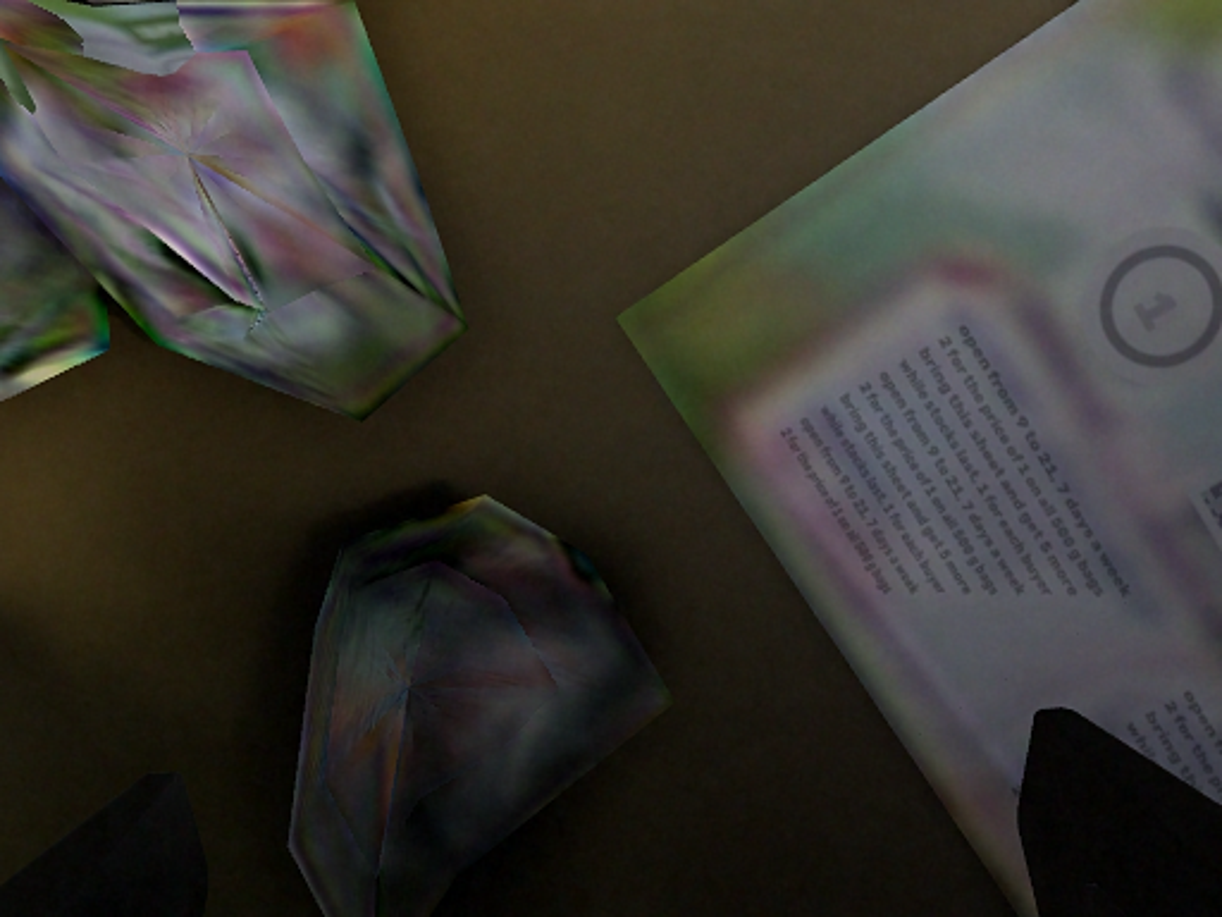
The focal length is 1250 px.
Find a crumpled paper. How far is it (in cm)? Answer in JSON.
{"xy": [454, 672], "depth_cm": 15.5}
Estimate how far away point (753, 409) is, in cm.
16.3
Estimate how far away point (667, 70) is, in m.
0.157
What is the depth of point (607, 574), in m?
0.168
